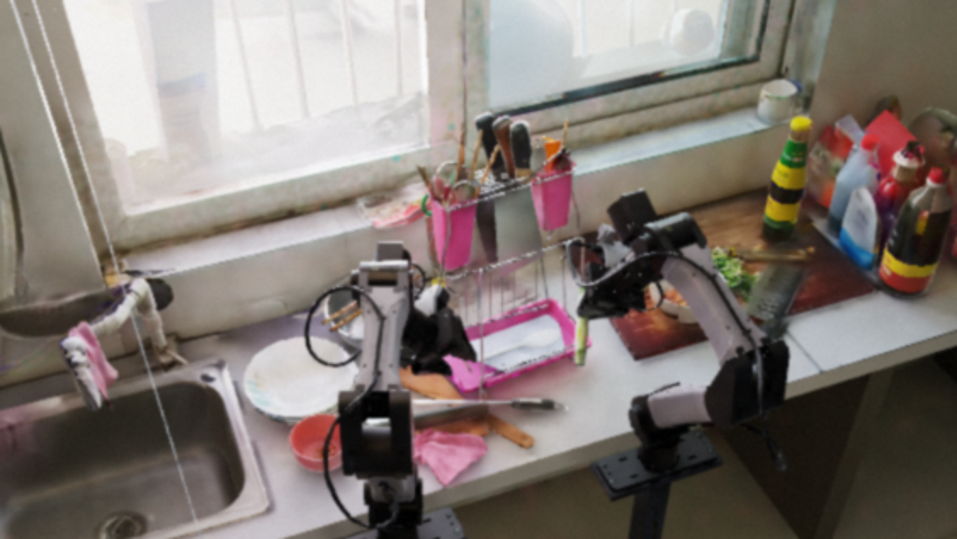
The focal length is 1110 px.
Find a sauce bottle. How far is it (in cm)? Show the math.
Location: (898, 266)
Opposite edges: (895, 293), (949, 166)
Size in the image = √((949 - 895)² + (293 - 166)²) = 138 px
Real size ≈ 27.0 cm
Depth = focal length · real size / size in the image = 1110 · 27.0 / 138 = 217.2 cm
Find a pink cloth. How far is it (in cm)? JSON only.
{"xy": [444, 448], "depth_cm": 189.2}
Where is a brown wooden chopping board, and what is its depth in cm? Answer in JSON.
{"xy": [830, 283], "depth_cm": 218.1}
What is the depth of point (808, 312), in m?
2.142
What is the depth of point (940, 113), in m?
2.270
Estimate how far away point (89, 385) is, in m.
1.808
